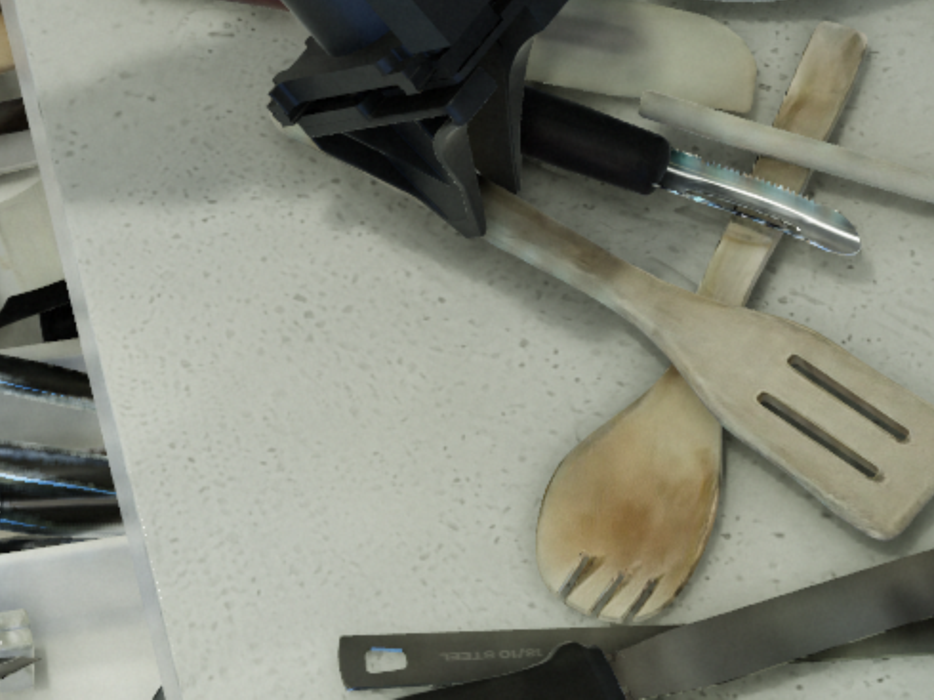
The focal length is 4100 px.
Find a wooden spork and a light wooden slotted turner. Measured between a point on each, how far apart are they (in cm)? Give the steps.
Wooden spork: at (652, 519), depth ≈ 145.9 cm
Light wooden slotted turner: at (683, 321), depth ≈ 149.5 cm
Difference across the image ≈ 7.1 cm
Depth difference = 149.5 - 145.9 = 3.6 cm
Distance = √(difference across the image² + depth difference²) = √(7.1² + 3.6²) = 8.0 cm
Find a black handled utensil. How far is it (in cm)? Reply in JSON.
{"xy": [652, 159], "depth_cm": 153.7}
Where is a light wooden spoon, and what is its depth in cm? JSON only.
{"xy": [717, 128], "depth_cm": 155.2}
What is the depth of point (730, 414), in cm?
147.3
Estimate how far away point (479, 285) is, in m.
1.526
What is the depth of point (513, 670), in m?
1.416
